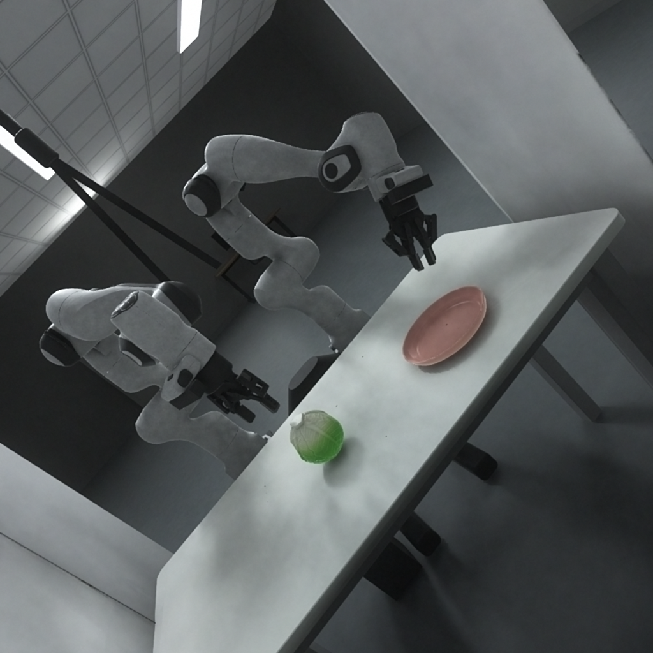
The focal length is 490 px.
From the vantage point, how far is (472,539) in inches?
61.12

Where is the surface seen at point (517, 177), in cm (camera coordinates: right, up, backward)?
(41.5, 32.4, -105.5)

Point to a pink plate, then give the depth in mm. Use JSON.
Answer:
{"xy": [447, 328], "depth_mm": 992}

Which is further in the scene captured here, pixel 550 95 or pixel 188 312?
pixel 188 312

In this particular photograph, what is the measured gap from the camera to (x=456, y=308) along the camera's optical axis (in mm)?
1021

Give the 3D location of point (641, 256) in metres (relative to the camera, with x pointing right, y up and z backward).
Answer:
(0.648, 0.144, -0.997)

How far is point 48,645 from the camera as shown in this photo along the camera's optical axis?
82.7 cm

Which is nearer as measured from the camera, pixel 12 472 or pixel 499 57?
pixel 499 57

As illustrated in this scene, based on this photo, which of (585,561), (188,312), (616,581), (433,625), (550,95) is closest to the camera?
(550,95)

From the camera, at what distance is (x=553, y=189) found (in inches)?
39.75

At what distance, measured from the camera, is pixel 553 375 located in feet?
4.74

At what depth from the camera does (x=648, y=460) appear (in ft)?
4.27

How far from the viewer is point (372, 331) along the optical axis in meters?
1.29

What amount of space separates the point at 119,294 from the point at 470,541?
1.28m

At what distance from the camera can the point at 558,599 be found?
1.23 meters

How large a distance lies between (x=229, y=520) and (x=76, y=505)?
1.551 feet

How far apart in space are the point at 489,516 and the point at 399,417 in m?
0.88

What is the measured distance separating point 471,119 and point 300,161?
404 millimetres
